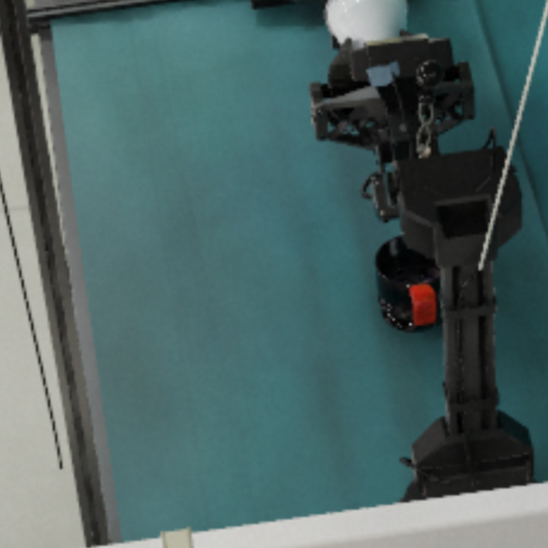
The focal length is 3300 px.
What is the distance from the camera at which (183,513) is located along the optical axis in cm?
304.8

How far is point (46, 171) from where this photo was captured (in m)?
2.370

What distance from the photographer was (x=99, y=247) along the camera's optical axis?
332.4cm

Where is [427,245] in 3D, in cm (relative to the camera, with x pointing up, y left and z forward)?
(2.3, -12.3, 266.3)

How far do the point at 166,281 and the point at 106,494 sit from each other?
286mm

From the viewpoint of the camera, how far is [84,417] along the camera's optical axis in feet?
8.346

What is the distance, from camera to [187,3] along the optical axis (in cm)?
359.8

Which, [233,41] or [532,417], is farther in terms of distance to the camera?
[233,41]

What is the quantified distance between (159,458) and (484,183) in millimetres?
585

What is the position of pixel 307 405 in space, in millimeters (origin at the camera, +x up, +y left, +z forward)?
(-125, -32, 3139)

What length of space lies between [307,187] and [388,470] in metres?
0.409

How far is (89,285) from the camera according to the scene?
10.773ft

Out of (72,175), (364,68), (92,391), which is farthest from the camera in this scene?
(72,175)

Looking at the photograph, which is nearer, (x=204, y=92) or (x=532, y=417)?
(x=532, y=417)

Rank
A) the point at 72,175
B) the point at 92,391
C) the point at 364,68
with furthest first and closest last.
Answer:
1. the point at 72,175
2. the point at 92,391
3. the point at 364,68

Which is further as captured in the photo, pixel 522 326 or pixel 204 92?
pixel 204 92

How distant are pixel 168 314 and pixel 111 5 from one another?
0.484 m

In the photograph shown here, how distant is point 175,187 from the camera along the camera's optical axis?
11.098 feet

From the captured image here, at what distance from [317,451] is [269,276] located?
9.75 inches

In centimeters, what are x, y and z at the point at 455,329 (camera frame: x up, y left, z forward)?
(-4.5, -14.9, 270.7)

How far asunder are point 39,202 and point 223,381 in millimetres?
799

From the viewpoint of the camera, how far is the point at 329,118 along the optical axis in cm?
305.8

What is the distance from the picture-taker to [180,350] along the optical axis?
3207 mm
